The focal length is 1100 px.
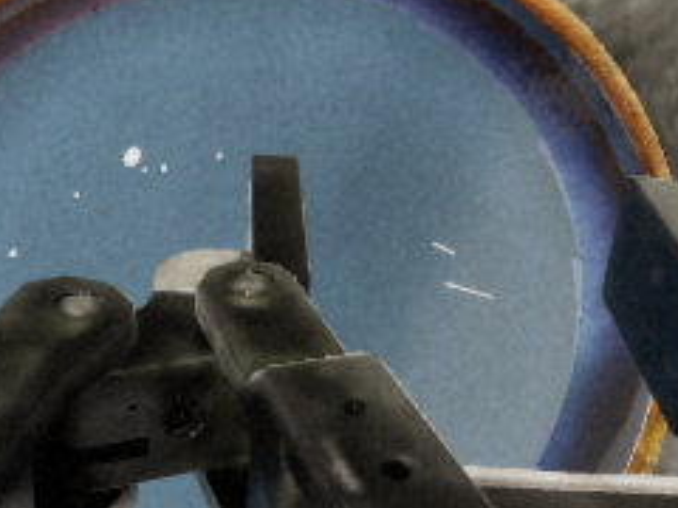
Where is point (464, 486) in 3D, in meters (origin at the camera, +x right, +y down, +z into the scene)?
(0.010, 0.018, 0.089)

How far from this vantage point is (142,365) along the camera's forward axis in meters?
0.117

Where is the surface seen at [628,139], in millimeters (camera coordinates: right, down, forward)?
(70, -28, 276)

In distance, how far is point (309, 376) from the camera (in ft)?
0.329

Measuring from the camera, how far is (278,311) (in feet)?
0.387

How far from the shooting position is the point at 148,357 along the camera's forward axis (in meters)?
0.119

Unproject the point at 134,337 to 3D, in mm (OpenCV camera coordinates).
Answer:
(-22, 9, 118)

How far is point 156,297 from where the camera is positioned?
0.426 ft

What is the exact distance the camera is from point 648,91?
1.045 feet

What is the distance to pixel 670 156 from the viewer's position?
1.074 feet

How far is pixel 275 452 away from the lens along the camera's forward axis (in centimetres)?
10.0

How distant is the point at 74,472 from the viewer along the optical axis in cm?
12.1
